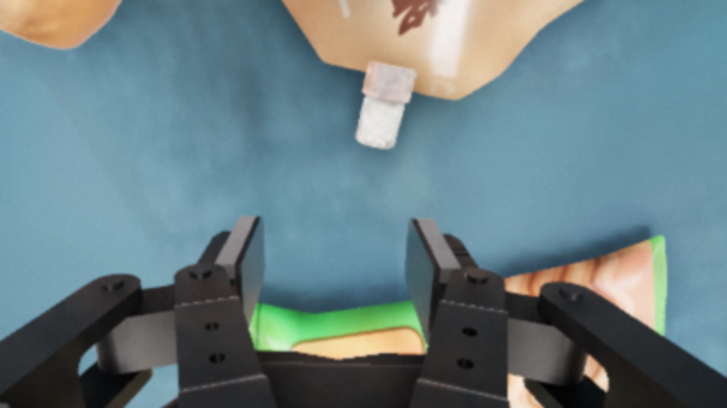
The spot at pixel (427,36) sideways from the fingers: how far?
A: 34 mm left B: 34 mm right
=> B
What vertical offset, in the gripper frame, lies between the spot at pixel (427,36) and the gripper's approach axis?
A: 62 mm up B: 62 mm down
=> A
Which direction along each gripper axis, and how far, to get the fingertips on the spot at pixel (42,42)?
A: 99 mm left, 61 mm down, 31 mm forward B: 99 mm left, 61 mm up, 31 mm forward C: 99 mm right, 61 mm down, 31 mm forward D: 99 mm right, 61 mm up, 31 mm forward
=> B
